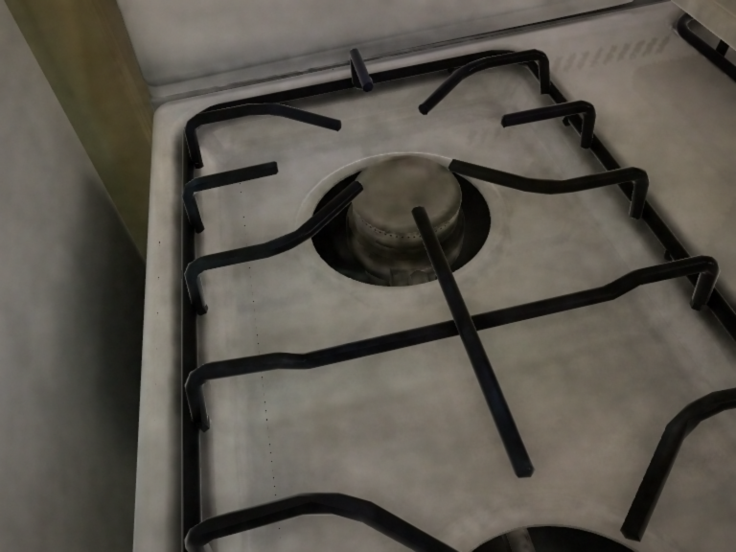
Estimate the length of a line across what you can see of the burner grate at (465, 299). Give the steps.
Real span ~ 23.5 cm
Edges: (182, 299), (724, 299)
Apparent span = 724 - 182 = 542 px
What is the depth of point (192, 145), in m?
0.351
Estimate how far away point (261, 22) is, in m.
0.394
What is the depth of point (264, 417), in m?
0.271
